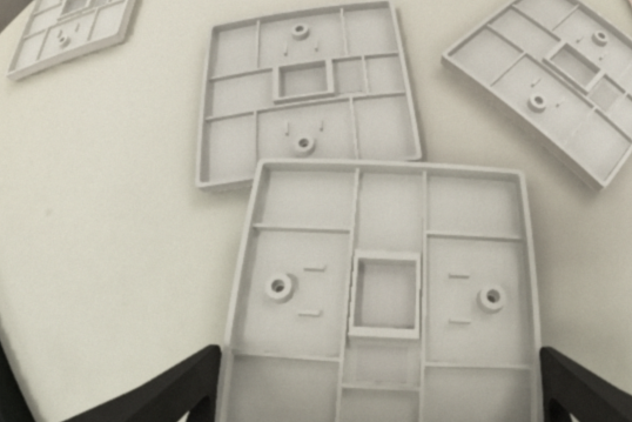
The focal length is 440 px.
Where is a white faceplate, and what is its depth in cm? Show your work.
Pixel: (358, 266)
Endpoints: (230, 299), (538, 313)
Apparent size = sqrt((538 - 230)^2 + (313 - 299)^2) = 308 px
Real size: about 9.1 cm
Distance = focal length * real size / apparent size = 440 * 9.1 / 308 = 13.0 cm
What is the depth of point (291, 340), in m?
0.123
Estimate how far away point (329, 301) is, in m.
0.127
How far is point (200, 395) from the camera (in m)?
0.100
